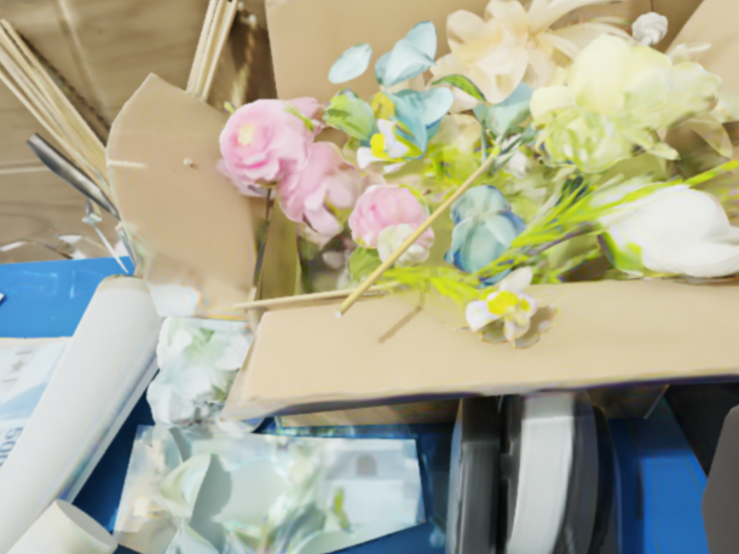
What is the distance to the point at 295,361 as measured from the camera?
18.5cm

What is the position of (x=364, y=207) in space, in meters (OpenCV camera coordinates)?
(-0.004, -0.032, 0.260)

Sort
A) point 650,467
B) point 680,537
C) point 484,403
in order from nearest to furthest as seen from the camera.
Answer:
point 484,403
point 680,537
point 650,467

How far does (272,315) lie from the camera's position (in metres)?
0.225

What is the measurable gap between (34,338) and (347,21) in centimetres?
30.2

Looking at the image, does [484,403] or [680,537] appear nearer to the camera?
[484,403]

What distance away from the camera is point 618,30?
0.967ft

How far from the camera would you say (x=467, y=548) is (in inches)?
7.81

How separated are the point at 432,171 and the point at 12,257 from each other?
36.0 cm

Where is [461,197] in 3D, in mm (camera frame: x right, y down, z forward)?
(44, -38, 278)

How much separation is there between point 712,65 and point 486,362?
232 mm

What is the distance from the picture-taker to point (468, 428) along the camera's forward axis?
0.223m

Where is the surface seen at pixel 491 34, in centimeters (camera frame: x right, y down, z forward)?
(6.0, -12.2, 29.5)

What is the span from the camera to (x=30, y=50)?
12.70 inches

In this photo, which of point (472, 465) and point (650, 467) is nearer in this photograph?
point (472, 465)

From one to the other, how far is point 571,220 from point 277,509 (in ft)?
0.631

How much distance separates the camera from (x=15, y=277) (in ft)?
1.337

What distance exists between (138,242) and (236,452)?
0.413 ft

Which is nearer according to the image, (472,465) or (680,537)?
(472,465)

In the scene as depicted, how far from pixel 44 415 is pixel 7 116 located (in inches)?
8.76

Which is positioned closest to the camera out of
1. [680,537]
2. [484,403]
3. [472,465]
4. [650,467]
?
[472,465]

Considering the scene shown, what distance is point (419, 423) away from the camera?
303 millimetres

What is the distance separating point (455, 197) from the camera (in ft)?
0.773
